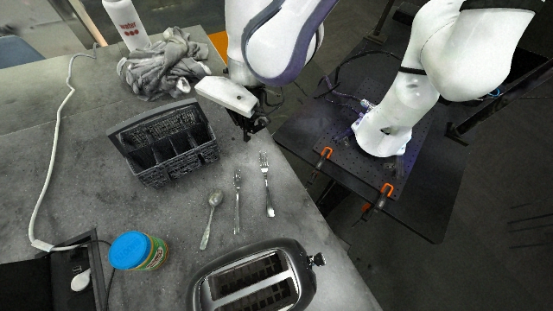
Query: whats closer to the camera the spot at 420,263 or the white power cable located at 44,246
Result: The white power cable located at 44,246, by the look of it.
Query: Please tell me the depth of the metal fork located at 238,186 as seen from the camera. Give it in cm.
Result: It's 64.3 centimetres away.
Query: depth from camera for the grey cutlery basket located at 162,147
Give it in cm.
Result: Approximately 59.7 centimetres.
